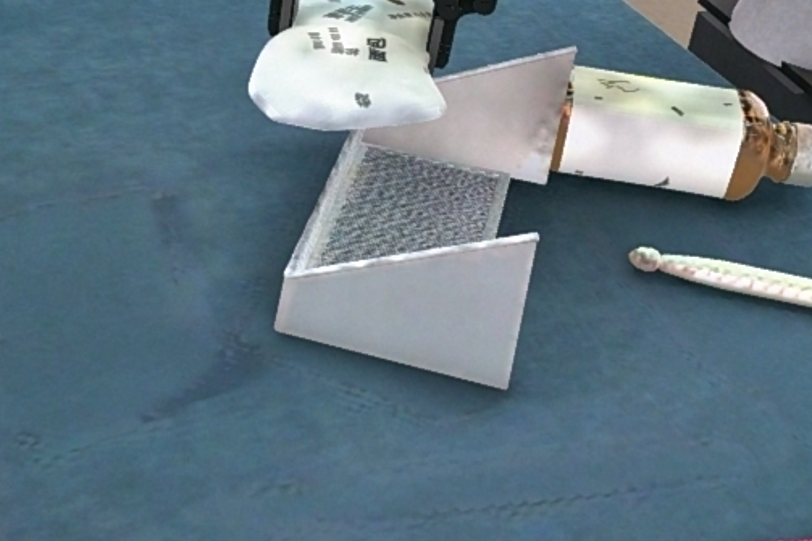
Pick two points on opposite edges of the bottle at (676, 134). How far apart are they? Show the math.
True size ≈ 7.2 cm
Opposite edges: (667, 188), (685, 82)
Size in pixels = √((685 − 667)² + (188 − 82)²) = 108 px
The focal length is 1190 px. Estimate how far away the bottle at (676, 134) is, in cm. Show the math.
Distance = focal length × true size ÷ size in pixels = 1190 × 7.2 ÷ 108 = 79.3 cm
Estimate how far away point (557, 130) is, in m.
0.758
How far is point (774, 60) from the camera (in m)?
0.960
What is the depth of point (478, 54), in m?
0.922
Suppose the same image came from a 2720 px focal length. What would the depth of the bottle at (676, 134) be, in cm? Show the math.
Distance = focal length × true size ÷ size in pixels = 2720 × 7.2 ÷ 108 = 181.3 cm
